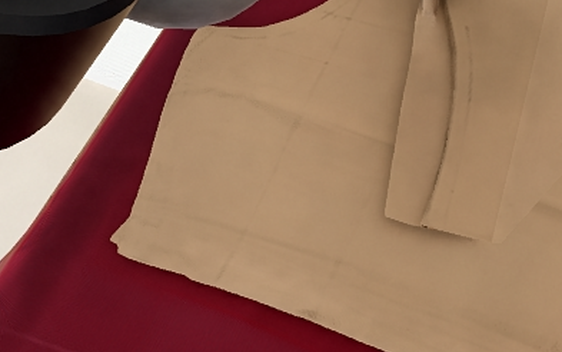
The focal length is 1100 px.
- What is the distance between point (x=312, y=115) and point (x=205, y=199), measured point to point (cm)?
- ~8.3 centimeters
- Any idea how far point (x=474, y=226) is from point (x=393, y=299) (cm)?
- ~6.2 centimeters
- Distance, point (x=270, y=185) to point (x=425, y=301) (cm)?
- ~11.7 centimeters
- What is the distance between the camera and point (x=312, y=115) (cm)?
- ~66.7 centimeters
